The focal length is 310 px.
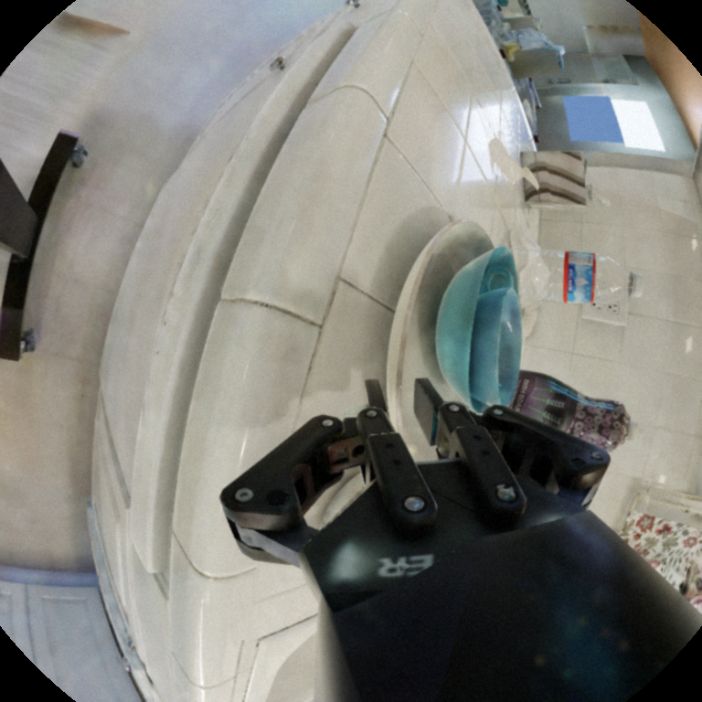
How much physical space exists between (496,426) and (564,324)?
2.009ft

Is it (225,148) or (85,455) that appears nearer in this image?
(225,148)

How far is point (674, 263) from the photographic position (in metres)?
0.392

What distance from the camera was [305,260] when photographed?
0.475ft

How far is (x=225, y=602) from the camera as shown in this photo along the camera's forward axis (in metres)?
0.134

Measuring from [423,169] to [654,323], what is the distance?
2.044 feet

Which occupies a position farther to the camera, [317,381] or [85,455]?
[85,455]

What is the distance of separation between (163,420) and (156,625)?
0.253 metres

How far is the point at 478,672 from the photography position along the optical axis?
0.017m

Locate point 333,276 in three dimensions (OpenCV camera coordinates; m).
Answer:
(-0.010, -0.040, 0.163)

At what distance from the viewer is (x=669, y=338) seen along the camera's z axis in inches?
15.42

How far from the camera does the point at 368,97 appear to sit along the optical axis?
152 millimetres

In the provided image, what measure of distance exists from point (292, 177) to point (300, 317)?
0.078 meters

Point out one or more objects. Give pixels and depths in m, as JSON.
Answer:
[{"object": "clear water bottle", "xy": [569, 280], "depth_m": 0.286}]

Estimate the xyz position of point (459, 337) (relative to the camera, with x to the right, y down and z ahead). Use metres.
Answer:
(0.073, -0.009, 0.199)

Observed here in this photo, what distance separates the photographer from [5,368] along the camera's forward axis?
0.478 meters

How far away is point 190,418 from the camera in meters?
0.157

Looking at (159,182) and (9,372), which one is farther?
(159,182)
